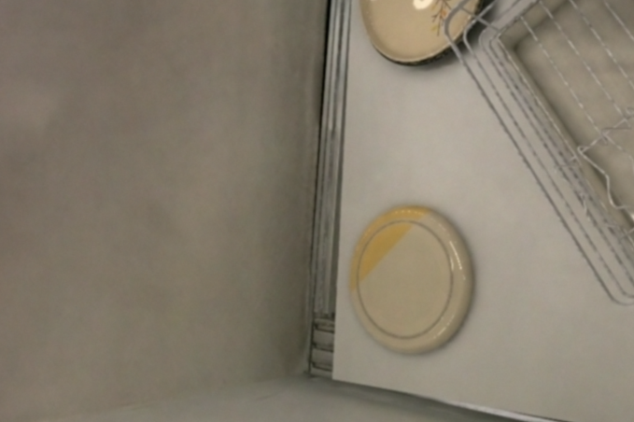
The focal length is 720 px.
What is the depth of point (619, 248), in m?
0.870
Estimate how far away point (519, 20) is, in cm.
92.2
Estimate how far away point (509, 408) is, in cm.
93.3
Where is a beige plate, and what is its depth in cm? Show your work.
Location: (429, 286)
Edges: (411, 205), (411, 352)
Size in the image = 352 - 205 = 147 px
Physical size ~ 20.8 cm
Distance = focal length * physical size / size in the image = 720 * 20.8 / 147 = 101.9 cm
